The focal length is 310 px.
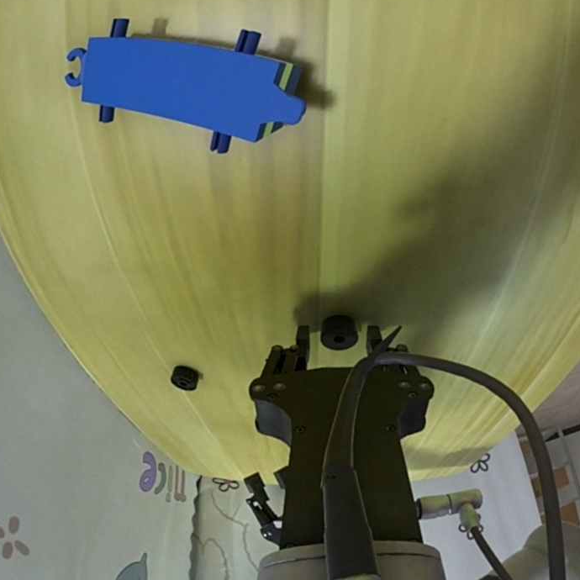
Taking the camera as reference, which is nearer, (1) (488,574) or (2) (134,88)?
(2) (134,88)

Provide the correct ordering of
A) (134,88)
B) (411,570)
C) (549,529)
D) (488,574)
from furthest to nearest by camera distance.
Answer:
(488,574)
(134,88)
(411,570)
(549,529)

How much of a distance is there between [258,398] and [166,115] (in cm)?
12.6

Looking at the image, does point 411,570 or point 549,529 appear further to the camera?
point 411,570

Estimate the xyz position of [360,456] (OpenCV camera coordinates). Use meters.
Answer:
(0.024, 0.062, 0.099)

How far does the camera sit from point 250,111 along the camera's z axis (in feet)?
0.303

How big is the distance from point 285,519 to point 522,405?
0.247 ft

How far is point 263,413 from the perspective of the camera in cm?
13.7

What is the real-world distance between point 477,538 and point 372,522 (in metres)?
0.038

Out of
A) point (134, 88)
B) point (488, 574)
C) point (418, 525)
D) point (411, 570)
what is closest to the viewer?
point (411, 570)

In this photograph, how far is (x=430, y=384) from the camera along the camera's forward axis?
0.435 ft

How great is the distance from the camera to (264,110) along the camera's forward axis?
9.1 cm

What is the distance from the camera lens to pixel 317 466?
0.318 feet

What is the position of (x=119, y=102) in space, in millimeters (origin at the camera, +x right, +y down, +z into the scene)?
(-73, -76, 98)

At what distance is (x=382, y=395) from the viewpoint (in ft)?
0.427

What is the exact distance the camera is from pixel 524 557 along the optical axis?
0.222 meters

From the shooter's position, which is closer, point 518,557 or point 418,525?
point 418,525

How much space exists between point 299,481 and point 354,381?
0.046 meters

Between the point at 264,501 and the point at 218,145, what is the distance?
31.9 centimetres

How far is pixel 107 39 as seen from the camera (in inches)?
3.16

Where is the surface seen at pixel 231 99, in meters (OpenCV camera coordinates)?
(-0.022, -0.065, 0.091)

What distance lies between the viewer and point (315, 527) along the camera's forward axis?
7.4cm
